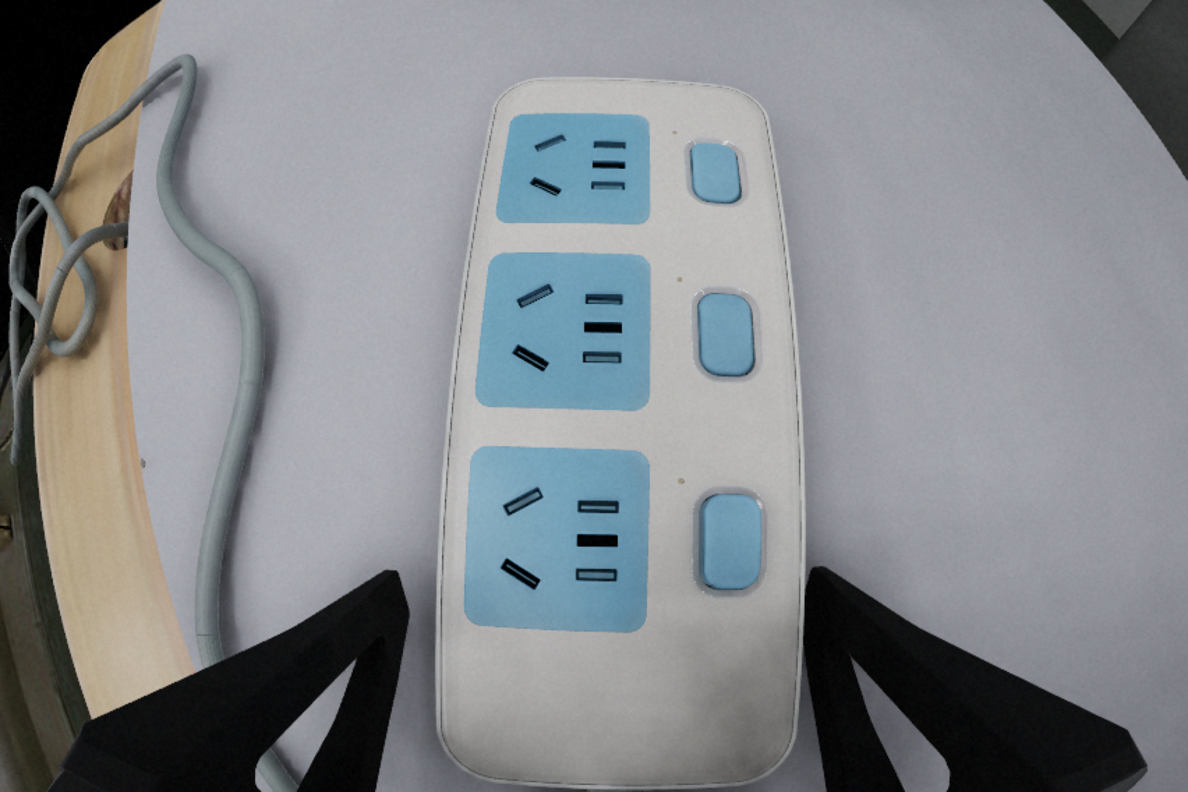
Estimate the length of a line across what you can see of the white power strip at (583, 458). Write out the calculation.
True span ≈ 7.1 cm
Edges: (443, 455), (804, 464)
Apparent span = sqrt((804 - 443)^2 + (464 - 455)^2) = 361 px
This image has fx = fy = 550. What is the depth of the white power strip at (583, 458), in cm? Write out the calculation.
Depth = focal length * true span / apparent span = 550 * 7.1 / 361 = 10.8 cm
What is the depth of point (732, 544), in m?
0.097
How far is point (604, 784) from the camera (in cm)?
9.3
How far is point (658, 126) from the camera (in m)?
0.119
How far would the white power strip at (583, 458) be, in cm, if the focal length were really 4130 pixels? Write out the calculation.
Depth = focal length * true span / apparent span = 4130 * 7.1 / 361 = 81.2 cm
